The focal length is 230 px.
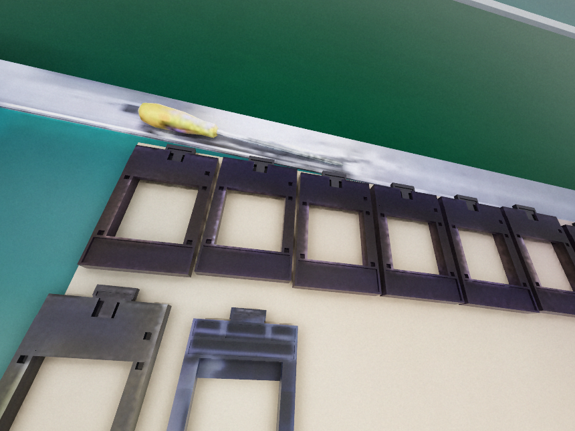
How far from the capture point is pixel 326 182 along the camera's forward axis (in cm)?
16.7

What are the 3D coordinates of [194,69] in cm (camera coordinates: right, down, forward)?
(-9.1, -14.2, 23.1)

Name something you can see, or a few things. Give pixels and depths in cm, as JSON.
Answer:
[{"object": "plastic latch", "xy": [243, 313], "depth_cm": 12.1}]

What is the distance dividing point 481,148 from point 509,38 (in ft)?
1.23

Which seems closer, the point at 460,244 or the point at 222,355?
the point at 222,355

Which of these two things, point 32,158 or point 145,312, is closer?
point 145,312

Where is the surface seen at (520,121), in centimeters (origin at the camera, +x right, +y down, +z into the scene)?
(30.1, -12.1, 29.3)

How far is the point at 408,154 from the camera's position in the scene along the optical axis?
21.3cm

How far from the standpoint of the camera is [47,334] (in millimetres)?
103

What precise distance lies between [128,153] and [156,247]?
83 millimetres

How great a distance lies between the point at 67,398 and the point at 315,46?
369 millimetres

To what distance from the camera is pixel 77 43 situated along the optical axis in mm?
220

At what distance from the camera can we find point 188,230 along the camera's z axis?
0.440 ft

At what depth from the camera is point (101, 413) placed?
0.10m

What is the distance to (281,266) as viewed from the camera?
13.5 centimetres

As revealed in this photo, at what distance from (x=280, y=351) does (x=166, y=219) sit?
9.9 cm

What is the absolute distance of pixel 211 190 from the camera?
0.15 m

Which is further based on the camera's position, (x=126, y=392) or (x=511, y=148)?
(x=511, y=148)
